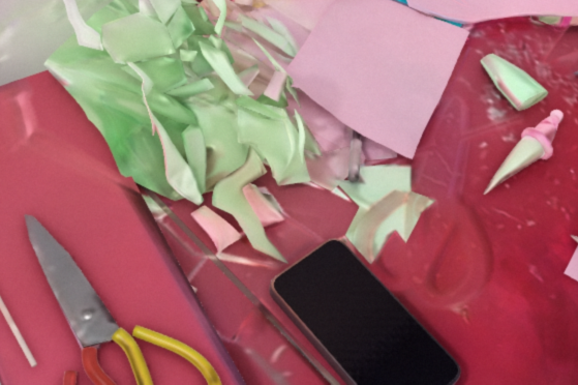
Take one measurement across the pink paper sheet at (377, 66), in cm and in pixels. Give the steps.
Real size: about 15.0 cm
Edges: (310, 35), (441, 95)
Size in pixels = sqrt((441 - 310)^2 + (95 - 35)^2) = 144 px
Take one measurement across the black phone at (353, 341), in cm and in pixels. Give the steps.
Real size: about 8.1 cm
Edges: (329, 364), (397, 299)
Size in pixels = sqrt((397 - 329)^2 + (364 - 299)^2) = 94 px
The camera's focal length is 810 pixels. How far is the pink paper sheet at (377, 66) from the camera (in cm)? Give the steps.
Distance from the camera = focal length * real size / size in pixels = 810 * 15.0 / 144 = 84.4 cm
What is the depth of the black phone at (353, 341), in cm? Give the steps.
Distance from the camera = focal length * real size / size in pixels = 810 * 8.1 / 94 = 69.8 cm
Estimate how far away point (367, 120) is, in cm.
78.1
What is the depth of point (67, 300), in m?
0.625
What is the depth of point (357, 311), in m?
0.676
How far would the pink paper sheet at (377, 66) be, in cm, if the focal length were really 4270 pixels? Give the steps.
Distance from the camera = focal length * real size / size in pixels = 4270 * 15.0 / 144 = 444.8 cm
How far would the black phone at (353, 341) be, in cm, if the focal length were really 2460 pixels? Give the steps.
Distance from the camera = focal length * real size / size in pixels = 2460 * 8.1 / 94 = 212.0 cm
